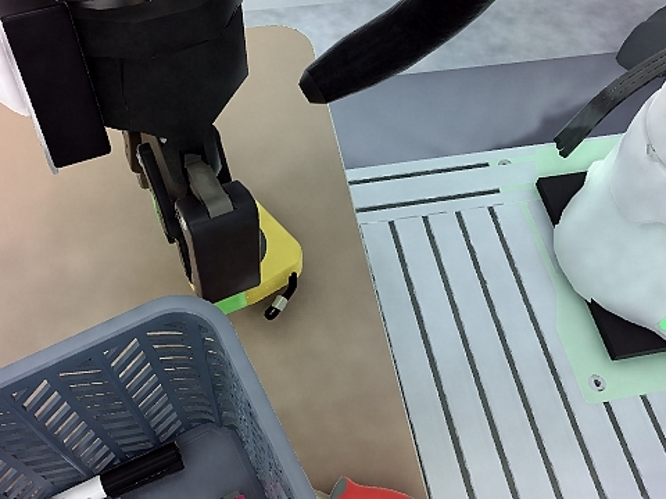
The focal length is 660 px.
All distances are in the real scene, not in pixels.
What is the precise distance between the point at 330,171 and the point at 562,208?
9.49 inches

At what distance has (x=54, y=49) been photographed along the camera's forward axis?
22.0 centimetres

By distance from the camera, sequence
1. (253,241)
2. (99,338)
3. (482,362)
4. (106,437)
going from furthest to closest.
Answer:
(482,362)
(106,437)
(253,241)
(99,338)

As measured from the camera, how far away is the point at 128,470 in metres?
0.31

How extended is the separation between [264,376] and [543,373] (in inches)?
9.58

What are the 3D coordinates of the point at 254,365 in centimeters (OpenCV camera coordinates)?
(-4.3, 6.4, 36.2)

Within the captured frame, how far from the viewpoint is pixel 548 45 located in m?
1.80

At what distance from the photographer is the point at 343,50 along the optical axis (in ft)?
0.93

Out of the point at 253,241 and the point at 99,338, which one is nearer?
the point at 99,338

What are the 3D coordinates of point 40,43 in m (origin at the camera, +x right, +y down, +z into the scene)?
(-0.096, -0.068, 0.217)

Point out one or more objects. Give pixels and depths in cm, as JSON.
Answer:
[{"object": "marker pen", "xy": [129, 480], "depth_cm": 31.3}]

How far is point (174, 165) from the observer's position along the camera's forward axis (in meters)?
0.26

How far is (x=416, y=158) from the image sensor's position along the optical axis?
5.182ft

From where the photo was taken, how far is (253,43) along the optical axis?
1.610 feet

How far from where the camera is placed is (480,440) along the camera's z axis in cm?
47.2

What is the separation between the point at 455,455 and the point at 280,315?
0.596 ft

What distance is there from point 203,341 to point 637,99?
1.73m

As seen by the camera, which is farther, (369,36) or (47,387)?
(369,36)
